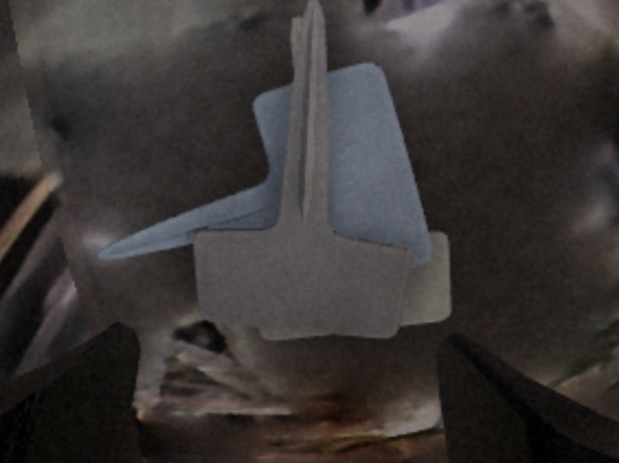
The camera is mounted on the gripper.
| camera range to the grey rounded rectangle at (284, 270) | 6.4 in. |
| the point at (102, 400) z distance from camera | 4.5 in. |
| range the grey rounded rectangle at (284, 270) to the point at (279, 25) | 2.7 in. |
